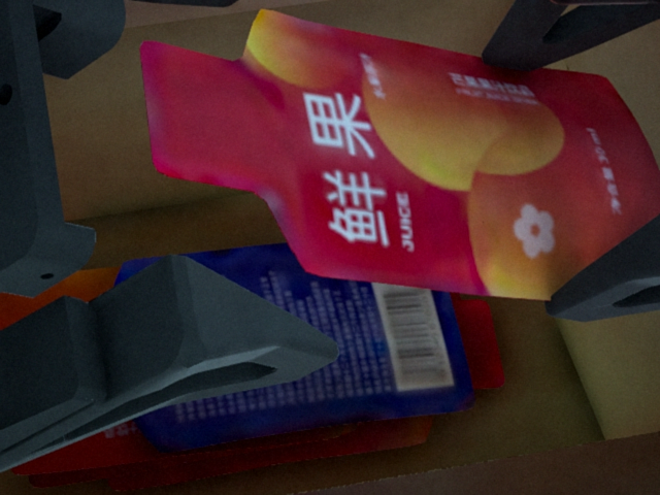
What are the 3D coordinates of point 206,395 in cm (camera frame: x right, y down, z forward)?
(-2.5, 3.1, 44.6)

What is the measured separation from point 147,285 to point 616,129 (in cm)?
17.5

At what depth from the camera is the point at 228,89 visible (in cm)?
46.3

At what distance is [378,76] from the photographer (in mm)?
492

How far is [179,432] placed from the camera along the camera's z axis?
2.225 ft

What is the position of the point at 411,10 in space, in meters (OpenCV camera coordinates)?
(0.025, -0.073, 0.664)

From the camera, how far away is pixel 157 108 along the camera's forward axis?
0.45 metres

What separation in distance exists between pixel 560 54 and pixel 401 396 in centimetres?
20.1

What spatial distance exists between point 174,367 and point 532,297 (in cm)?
13.1

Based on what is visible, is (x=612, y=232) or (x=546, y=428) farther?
(x=546, y=428)

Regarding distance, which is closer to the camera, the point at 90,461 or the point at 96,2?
the point at 96,2

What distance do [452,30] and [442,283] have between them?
218mm

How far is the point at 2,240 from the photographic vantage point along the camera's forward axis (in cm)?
37.3

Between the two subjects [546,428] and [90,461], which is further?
[546,428]

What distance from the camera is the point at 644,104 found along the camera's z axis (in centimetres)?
61.4

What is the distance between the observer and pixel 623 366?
2.248ft

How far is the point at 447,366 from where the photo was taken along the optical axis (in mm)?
703

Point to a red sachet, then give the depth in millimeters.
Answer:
[407, 131], 486 millimeters
